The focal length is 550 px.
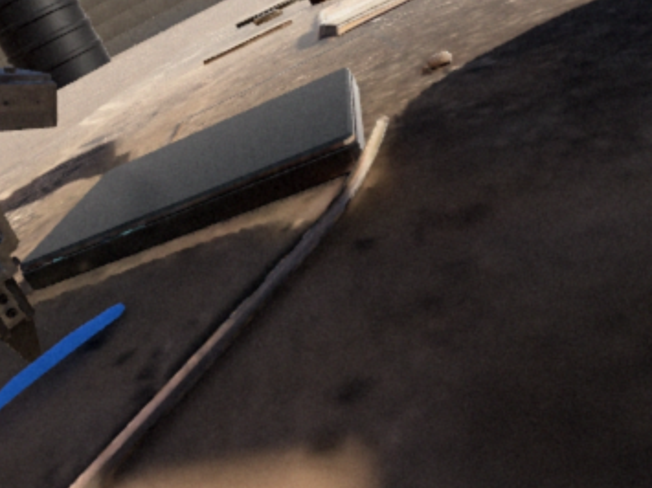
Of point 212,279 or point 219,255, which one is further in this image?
point 219,255

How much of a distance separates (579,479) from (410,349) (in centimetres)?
7.6

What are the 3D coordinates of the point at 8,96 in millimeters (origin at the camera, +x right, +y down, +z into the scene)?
(-151, -70, 237)

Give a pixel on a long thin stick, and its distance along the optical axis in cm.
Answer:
[166,400], 25.1 cm

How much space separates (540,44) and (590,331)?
0.33m

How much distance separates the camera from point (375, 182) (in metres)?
0.37

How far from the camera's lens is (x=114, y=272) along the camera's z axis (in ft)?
1.40

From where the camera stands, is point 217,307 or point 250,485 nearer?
point 250,485

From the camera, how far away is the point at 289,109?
20.23 inches

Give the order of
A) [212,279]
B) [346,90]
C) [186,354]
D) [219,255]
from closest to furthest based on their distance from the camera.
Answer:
[186,354] → [212,279] → [219,255] → [346,90]

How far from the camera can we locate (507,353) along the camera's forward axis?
0.694ft

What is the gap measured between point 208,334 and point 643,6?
40.8 cm

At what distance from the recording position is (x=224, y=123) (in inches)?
22.69

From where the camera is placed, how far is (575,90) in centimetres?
36.6

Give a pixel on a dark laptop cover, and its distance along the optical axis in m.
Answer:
[267, 125], 0.497 m

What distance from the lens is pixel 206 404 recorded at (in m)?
0.25

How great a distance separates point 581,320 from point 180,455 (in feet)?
0.53

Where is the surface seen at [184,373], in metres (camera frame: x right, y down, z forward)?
(-0.068, 0.060, 0.260)

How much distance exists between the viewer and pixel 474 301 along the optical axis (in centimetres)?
24.0
